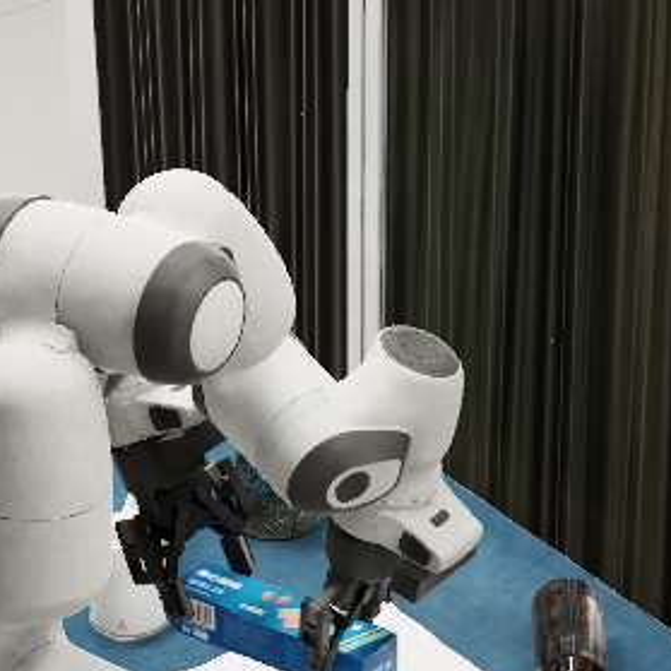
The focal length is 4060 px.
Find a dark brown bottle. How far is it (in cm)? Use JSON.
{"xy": [554, 633], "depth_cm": 361.0}
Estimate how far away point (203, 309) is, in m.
2.84
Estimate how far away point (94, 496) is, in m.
2.88
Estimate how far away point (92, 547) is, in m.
2.90
